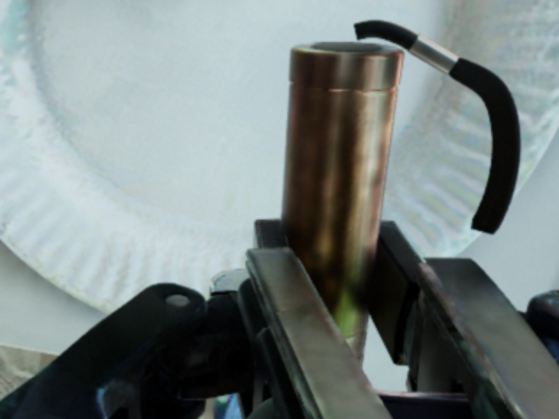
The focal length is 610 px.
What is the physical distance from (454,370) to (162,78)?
5.96 inches

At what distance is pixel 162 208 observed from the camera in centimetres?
23.5

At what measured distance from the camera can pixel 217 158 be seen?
0.753 feet

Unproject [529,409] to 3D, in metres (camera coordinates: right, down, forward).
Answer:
(0.031, 0.026, 0.082)

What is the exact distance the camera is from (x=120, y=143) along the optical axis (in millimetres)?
224

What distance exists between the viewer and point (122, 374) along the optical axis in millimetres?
95

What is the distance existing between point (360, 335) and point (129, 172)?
0.112 meters

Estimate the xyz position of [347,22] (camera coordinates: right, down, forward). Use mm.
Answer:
(22, -63, 216)

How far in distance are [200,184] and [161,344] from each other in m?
0.131

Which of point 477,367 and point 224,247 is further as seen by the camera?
point 224,247

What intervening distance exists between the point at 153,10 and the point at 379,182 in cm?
10.8

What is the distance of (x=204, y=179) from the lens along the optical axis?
0.232 meters

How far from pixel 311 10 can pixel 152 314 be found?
0.138 metres

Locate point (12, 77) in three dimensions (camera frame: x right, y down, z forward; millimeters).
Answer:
(-95, -47, 206)

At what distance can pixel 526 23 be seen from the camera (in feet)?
0.683

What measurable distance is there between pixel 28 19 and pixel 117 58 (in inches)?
1.32

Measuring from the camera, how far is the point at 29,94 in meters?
0.212

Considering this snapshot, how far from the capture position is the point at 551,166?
0.242 meters

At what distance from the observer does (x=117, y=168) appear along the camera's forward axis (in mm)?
228
